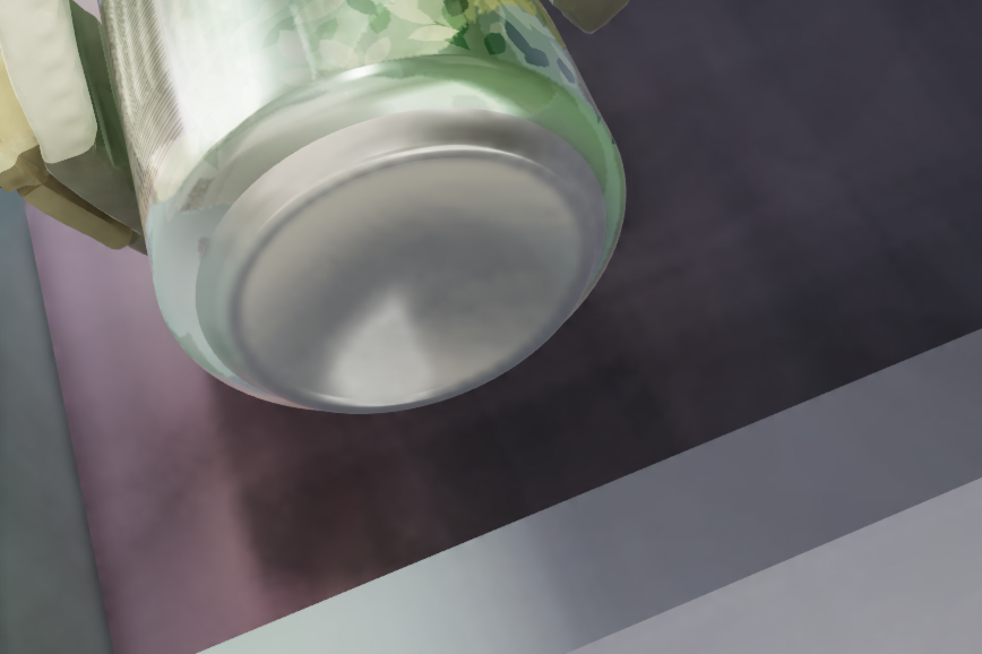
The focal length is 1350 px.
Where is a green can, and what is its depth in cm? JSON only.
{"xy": [430, 138], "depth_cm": 16.1}
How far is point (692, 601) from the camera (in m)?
0.14
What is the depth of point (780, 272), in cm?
27.7
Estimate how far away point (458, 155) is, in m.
0.16
